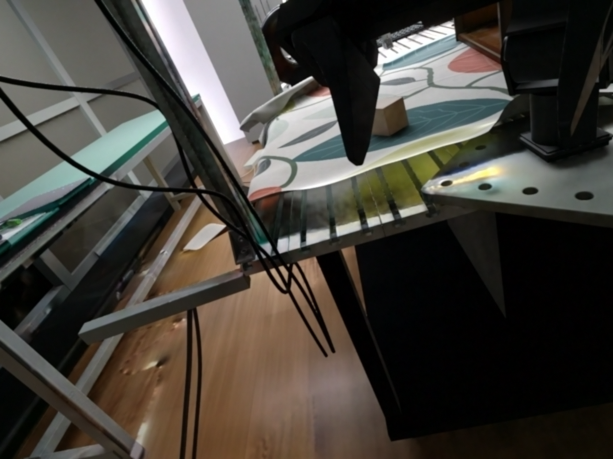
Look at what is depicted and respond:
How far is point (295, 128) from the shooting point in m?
0.896

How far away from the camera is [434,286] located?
114.3 centimetres

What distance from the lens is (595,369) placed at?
789mm

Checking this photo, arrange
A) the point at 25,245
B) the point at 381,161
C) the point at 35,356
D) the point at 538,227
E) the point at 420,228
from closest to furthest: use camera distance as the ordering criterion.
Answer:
1. the point at 381,161
2. the point at 538,227
3. the point at 35,356
4. the point at 25,245
5. the point at 420,228

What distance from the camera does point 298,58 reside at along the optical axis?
0.749 ft

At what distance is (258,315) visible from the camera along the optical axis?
1.525 metres

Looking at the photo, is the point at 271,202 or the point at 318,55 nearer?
the point at 318,55

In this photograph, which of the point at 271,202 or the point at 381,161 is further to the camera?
the point at 271,202

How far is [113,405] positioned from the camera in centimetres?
139.2

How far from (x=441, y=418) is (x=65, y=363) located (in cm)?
161.2

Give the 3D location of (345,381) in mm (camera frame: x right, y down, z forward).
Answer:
(119, 470, 1128)

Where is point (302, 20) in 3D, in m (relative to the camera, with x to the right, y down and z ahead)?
(-0.002, -0.113, 0.197)

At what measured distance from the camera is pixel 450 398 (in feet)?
2.775

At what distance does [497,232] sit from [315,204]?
1.661 feet

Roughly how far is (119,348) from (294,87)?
1400mm

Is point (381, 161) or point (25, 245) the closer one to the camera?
point (381, 161)

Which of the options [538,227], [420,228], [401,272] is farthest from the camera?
[420,228]

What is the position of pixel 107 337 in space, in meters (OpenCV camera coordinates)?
(-0.284, 0.155, 0.523)

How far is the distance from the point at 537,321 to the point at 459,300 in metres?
0.199

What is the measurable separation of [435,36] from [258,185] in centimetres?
96.0

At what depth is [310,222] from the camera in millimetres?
499

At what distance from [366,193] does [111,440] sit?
105.4cm

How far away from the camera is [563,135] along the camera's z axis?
5.48 inches
